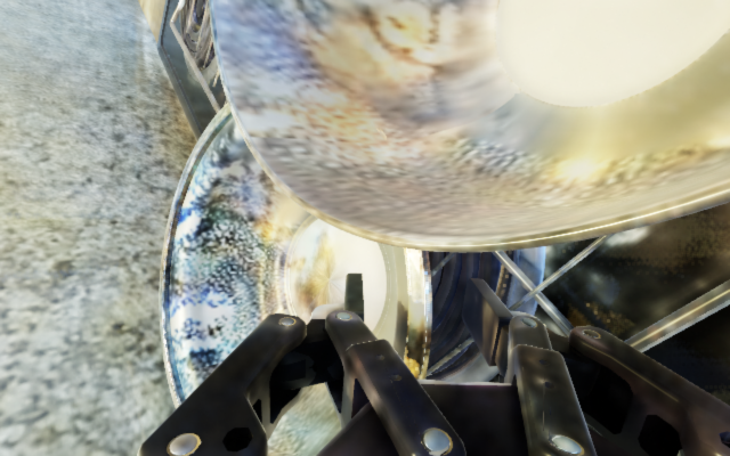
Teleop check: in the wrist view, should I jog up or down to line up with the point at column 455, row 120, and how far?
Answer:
In the gripper frame, the vertical correction needed to align with the point at column 455, row 120 is 78 mm up.
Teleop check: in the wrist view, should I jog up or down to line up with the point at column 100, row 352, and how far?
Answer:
In the gripper frame, the vertical correction needed to align with the point at column 100, row 352 is 108 mm down.
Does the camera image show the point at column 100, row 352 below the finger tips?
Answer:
Yep.
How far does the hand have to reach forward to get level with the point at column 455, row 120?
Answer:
The point at column 455, row 120 lies ahead of the gripper tips, along the gripper axis, by 20 mm.
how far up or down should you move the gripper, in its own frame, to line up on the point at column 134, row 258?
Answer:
The up/down offset of the point at column 134, row 258 from the tool axis, in the gripper frame, is 57 mm down.
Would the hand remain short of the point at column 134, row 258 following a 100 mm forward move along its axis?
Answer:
yep
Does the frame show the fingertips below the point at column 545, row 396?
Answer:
Nope.
